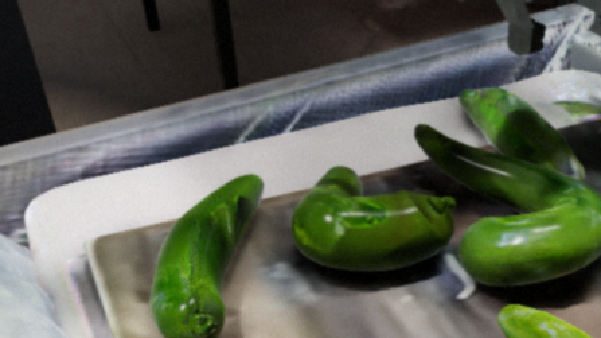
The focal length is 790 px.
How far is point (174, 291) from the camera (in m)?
0.379
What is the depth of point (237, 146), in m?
0.584
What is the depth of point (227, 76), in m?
2.059
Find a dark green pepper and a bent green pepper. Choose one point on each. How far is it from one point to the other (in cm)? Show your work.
Dark green pepper: pixel (186, 322), depth ≈ 36.7 cm
Bent green pepper: pixel (398, 241), depth ≈ 41.7 cm
Offset across the image ≈ 11.1 cm
Depth offset = 41.7 - 36.7 = 5.0 cm
Total distance = √(offset across the image² + depth offset²) = √(11.1² + 5.0²) = 12.2 cm
